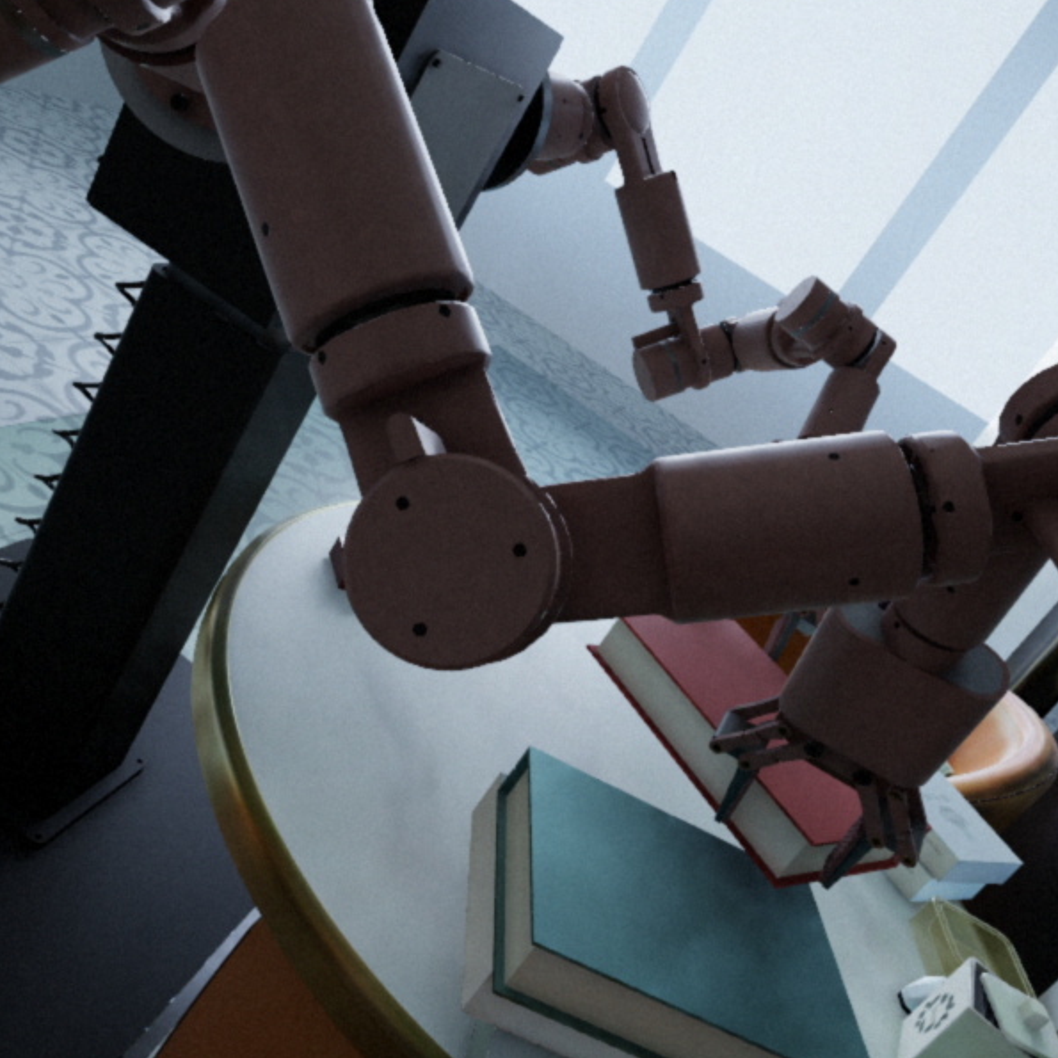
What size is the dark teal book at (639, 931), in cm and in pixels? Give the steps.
True size ≈ 22.6 cm
Edges: (496, 861), (864, 1041)
Size in the image = sqrt((864 - 496)^2 + (1041 - 861)^2) = 410 px
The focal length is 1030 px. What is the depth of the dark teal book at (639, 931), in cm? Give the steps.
Distance from the camera = focal length * true size / size in the image = 1030 * 22.6 / 410 = 56.8 cm
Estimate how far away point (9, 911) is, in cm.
95.4
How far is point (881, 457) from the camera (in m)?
0.388
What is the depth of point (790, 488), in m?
0.387
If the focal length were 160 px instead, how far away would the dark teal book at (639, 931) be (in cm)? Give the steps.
Distance from the camera = focal length * true size / size in the image = 160 * 22.6 / 410 = 8.8 cm
